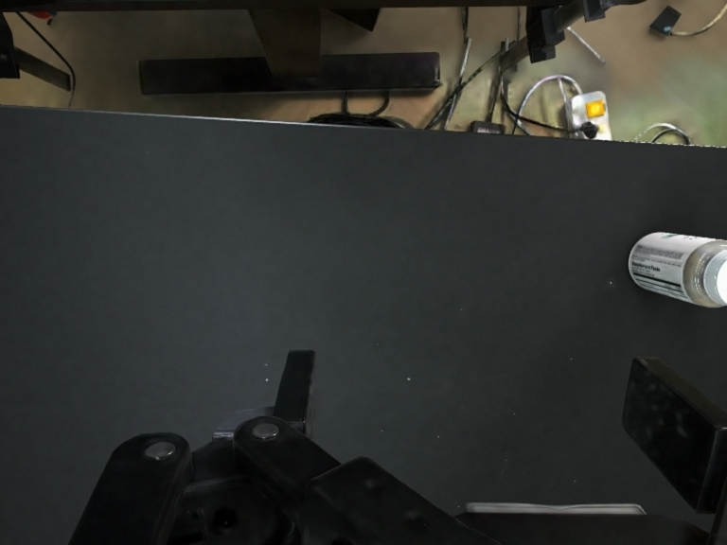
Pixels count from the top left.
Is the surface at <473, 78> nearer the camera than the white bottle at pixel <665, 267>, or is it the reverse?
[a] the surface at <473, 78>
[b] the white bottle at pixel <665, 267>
[b]
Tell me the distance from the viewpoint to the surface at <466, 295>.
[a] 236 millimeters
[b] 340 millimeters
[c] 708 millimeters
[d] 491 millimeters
[d]
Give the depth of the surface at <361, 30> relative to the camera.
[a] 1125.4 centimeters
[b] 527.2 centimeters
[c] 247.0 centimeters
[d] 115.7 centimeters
[d]
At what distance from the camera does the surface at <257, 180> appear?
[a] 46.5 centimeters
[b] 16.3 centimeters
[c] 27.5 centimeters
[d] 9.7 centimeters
[a]
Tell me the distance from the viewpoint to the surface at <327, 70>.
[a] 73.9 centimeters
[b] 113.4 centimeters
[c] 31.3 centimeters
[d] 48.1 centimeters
[b]
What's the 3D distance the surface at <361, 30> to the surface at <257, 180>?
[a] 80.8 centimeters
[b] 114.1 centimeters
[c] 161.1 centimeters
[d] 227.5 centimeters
[a]
